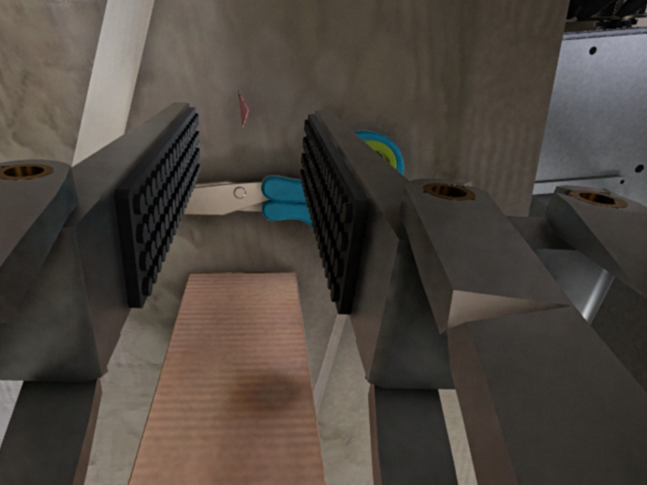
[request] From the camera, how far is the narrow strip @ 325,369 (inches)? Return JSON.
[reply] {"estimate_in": 9.8}
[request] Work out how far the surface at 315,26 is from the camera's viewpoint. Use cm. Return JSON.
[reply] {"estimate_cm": 17.5}
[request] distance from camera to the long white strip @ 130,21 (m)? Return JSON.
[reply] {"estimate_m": 0.161}
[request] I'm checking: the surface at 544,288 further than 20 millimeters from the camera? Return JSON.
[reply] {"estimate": true}
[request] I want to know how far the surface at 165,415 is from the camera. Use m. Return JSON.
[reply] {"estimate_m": 0.130}
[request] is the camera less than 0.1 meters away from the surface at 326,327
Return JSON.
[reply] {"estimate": false}
